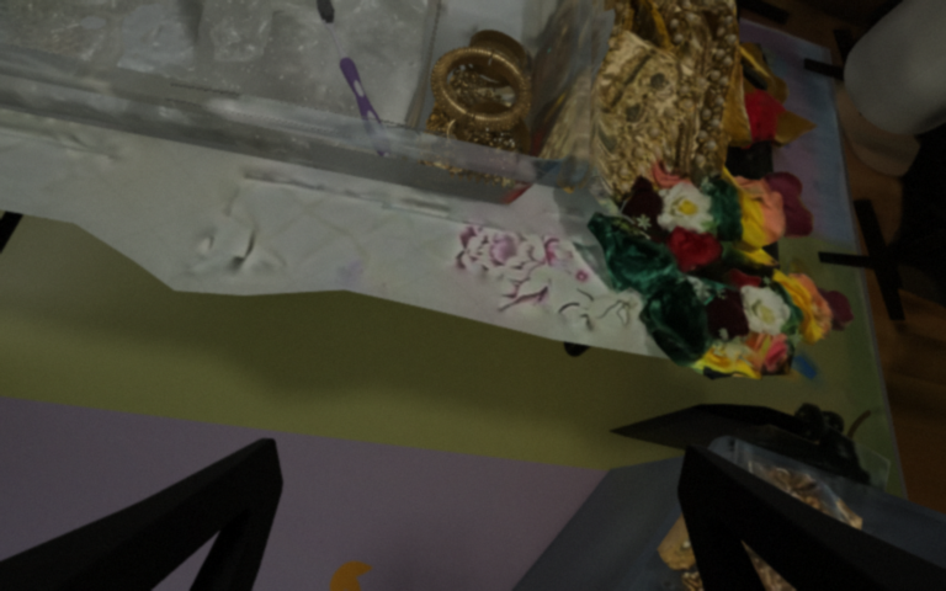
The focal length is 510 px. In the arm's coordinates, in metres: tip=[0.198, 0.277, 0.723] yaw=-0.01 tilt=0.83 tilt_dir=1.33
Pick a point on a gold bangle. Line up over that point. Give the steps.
Gold bangle: pixel (444, 91)
Going straight down, the gripper lands at: (364, 501)
Gap right in the image ≈ 0.024 m
Gap up in the image ≈ 0.349 m
Image right, in the arm's axes = (cos(yaw), sin(yaw)) = (cos(-0.01), sin(-0.01)) = (1.000, -0.010)
Image up, in the arm's axes = (-sin(yaw), cos(yaw)) = (0.010, 1.000)
Move = gap right × image right + gap up × image up = 0.024 × (1.000, -0.010) + 0.349 × (0.010, 1.000) = (0.027, 0.349) m
Goal = tip + move = (0.198, 0.277) + (0.027, 0.349) = (0.225, 0.626) m
Distance to move = √(0.027² + 0.349²) = 0.350 m
Lined up to begin with (within 0.02 m)? 0.350 ≥ 0.02, so no
